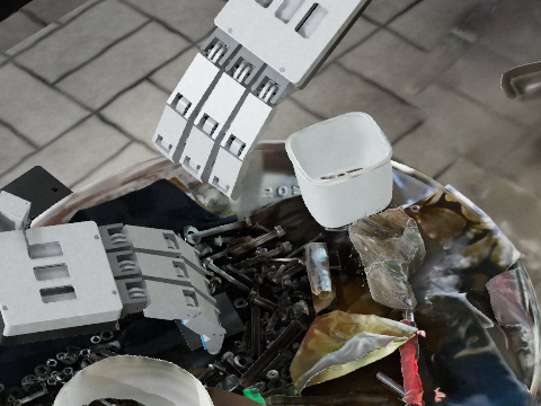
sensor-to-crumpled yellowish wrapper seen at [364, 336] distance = 2.11 m.
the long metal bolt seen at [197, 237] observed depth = 2.27 m.
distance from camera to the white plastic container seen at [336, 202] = 2.23 m.
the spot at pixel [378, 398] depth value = 2.09 m.
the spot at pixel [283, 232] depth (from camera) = 2.26 m.
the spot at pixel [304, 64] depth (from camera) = 2.03 m.
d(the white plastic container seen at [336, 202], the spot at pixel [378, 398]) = 0.23 m.
